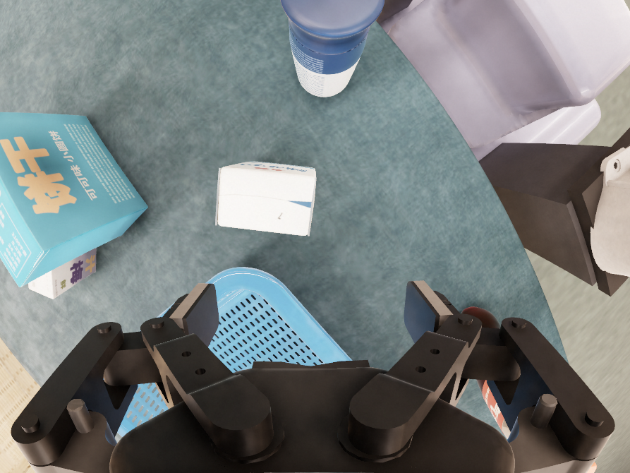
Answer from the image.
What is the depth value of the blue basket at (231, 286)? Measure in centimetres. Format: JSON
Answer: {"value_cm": 23.1}
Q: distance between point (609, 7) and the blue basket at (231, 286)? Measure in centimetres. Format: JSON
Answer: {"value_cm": 53.4}
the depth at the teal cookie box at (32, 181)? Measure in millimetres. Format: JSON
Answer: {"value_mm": 184}
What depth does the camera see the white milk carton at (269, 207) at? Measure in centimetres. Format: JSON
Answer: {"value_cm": 21.8}
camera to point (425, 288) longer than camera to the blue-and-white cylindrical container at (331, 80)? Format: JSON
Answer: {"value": false}
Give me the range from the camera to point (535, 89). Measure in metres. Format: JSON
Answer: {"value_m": 0.333}
